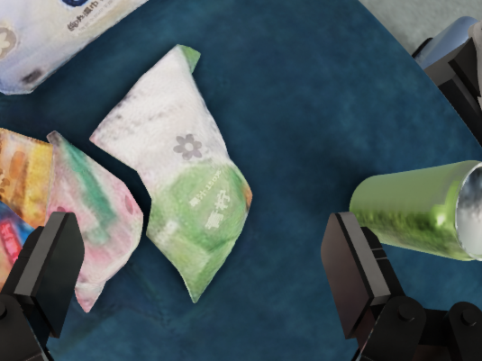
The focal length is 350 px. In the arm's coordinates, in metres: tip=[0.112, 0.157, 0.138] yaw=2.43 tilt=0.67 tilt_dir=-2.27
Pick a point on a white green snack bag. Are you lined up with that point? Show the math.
White green snack bag: at (186, 148)
Spot straight below the gripper: (205, 210)
Gap right in the image: about -0.013 m
Gap up in the image: about 0.043 m
Image right, in the arm's axes = (cos(yaw), sin(yaw)) = (cos(2.43), sin(2.43)) = (-0.757, 0.653)
Image up, in the arm's axes = (-sin(yaw), cos(yaw)) = (-0.653, -0.757)
Move = gap right * image right + gap up * image up = -0.013 * (-0.757, 0.653) + 0.043 * (-0.653, -0.757) = (-0.018, -0.041) m
Target = tip + move = (0.112, 0.157) + (-0.018, -0.041) = (0.094, 0.116) m
Distance to move = sqrt((-0.018)^2 + (-0.041)^2) = 0.045 m
Lined up (within 0.02 m)? 0.045 >= 0.02, so no
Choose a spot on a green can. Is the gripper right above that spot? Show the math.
Green can: at (432, 208)
Spot straight below the gripper: (205, 210)
Gap right in the image: about 0.120 m
Gap up in the image: about -0.001 m
Image right, in the arm's axes = (cos(yaw), sin(yaw)) = (cos(2.43), sin(2.43)) = (-0.757, 0.653)
Image up, in the arm's axes = (-sin(yaw), cos(yaw)) = (-0.653, -0.757)
Move = gap right * image right + gap up * image up = 0.120 * (-0.757, 0.653) + (-0.001) * (-0.653, -0.757) = (-0.090, 0.079) m
Target = tip + move = (0.112, 0.157) + (-0.090, 0.079) = (0.022, 0.236) m
Distance to move = sqrt((-0.090)^2 + 0.079^2) = 0.120 m
Lined up (within 0.02 m)? 0.120 >= 0.02, so no
